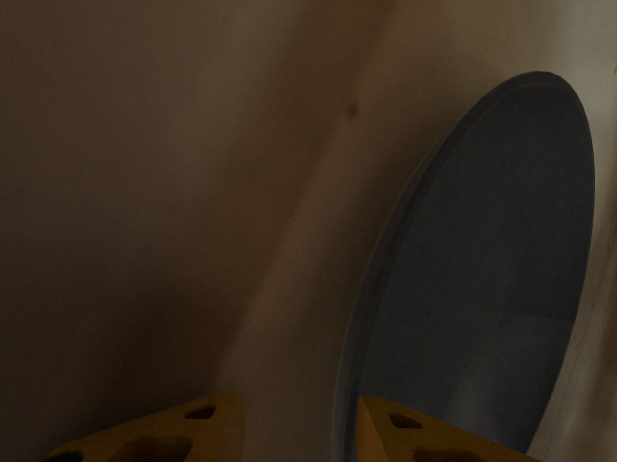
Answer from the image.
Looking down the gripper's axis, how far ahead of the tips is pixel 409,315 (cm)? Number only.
4.9
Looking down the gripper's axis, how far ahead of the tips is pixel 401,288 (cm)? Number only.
4.7
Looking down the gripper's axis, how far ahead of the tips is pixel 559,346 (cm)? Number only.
10.6
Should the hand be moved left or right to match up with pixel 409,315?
right
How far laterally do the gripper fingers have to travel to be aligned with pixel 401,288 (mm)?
32 right
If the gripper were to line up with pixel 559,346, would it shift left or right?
right
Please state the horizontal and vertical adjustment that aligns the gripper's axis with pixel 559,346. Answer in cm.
13.0 right, then 6.3 down
